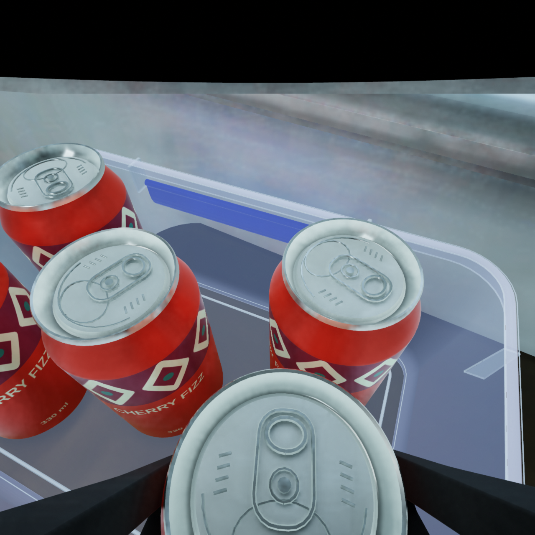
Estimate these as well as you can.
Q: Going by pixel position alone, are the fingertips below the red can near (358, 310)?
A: Yes
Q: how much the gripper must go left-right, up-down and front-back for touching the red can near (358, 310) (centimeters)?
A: Right 3.0 cm / up 5.1 cm / forward 1.4 cm
